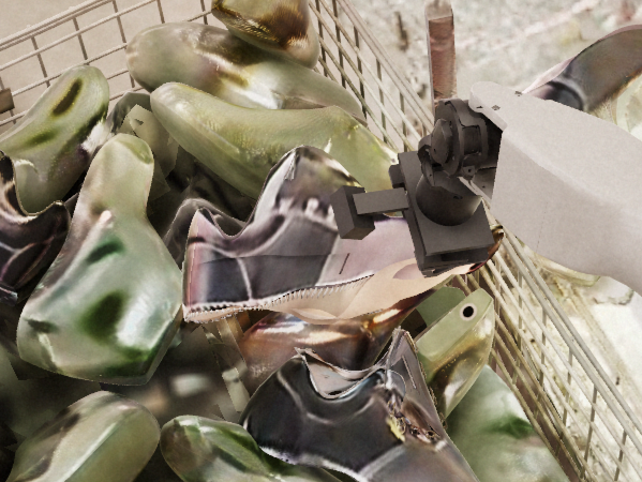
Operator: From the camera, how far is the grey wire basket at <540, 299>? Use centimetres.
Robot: Maybe 168 centimetres.
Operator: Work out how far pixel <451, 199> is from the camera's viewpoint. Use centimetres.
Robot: It's 151 centimetres away.
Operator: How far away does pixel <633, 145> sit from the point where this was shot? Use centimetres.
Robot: 138 centimetres from the camera.
